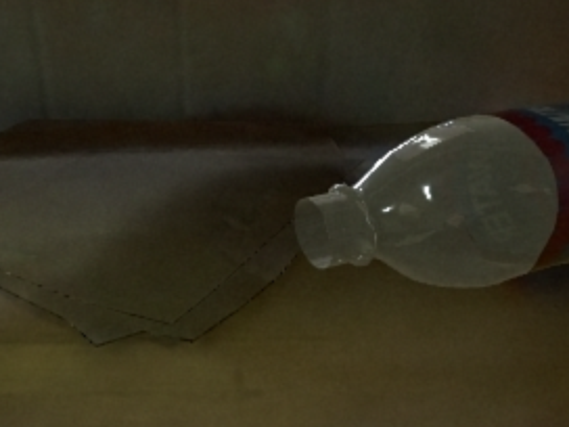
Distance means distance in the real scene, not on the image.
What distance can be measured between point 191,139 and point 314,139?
2.37 inches

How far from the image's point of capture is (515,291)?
23.5 cm

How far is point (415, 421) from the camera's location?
179mm

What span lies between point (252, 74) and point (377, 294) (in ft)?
0.710

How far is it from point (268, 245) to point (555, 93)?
24.2 cm

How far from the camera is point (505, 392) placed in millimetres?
191

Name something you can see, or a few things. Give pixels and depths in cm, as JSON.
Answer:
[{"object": "clear bottle", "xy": [421, 195], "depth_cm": 21.2}, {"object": "flat sheet", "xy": [72, 210], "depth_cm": 28.3}]

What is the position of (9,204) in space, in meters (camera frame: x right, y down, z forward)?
(-0.116, -0.005, 0.288)

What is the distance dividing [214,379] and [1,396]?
59mm

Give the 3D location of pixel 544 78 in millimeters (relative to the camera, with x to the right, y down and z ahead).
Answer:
(136, -70, 428)

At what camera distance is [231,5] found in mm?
400

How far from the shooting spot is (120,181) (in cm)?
31.0

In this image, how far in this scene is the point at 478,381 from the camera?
0.637ft

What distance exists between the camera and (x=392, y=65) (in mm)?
420

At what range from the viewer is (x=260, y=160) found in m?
0.331
